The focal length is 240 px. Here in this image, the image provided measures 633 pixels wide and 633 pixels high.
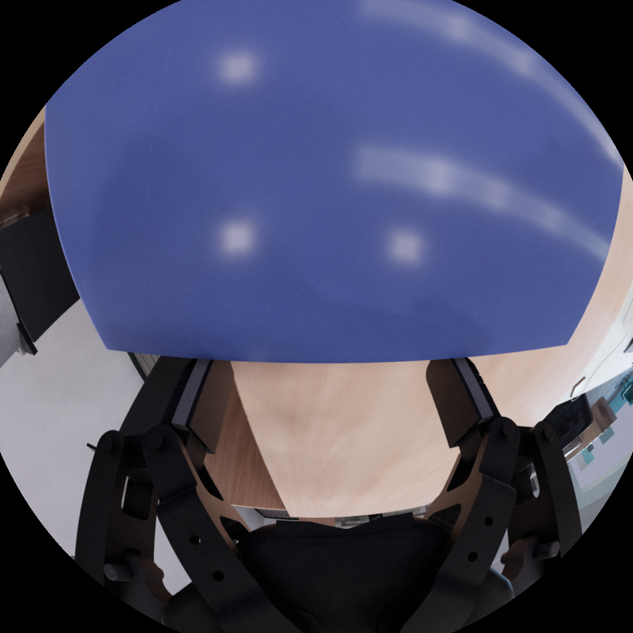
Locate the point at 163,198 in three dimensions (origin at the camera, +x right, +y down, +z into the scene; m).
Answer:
(-0.038, -0.030, 0.046)

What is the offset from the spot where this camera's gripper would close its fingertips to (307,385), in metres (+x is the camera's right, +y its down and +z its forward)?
(-0.012, 0.028, 0.045)

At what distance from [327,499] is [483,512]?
1.362ft

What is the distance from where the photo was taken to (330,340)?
0.234ft

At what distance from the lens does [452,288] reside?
60 millimetres

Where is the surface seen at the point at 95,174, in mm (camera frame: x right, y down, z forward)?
(-64, -41, 38)

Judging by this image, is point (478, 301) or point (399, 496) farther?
point (399, 496)

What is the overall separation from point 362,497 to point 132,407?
587 mm

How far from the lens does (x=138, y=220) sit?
0.158 feet

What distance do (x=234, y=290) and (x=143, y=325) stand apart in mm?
41

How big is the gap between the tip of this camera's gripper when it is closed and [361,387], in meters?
0.060

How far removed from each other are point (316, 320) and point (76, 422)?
1.600m

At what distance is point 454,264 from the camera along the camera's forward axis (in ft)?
0.184

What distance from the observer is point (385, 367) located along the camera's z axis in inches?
5.23

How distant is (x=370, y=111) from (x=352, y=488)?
40.0cm

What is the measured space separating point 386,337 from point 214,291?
0.052 metres

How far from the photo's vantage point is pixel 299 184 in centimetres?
4.6

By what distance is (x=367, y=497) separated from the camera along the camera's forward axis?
340mm

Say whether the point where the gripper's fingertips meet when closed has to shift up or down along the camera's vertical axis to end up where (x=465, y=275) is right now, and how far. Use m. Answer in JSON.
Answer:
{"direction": "up", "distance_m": 0.026}

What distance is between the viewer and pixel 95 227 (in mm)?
47

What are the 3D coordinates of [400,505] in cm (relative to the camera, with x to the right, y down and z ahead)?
(21.5, 48.3, 44.4)

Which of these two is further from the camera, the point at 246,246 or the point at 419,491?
the point at 419,491

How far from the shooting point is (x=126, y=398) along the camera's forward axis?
123.4 cm

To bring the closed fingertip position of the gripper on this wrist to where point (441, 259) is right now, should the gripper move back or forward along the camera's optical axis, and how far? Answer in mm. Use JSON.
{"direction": "back", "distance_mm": 41}

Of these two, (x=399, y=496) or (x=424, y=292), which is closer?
(x=424, y=292)

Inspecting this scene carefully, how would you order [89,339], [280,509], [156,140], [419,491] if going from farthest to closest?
[89,339] > [280,509] > [419,491] > [156,140]

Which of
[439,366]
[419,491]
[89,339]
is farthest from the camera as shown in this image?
[89,339]
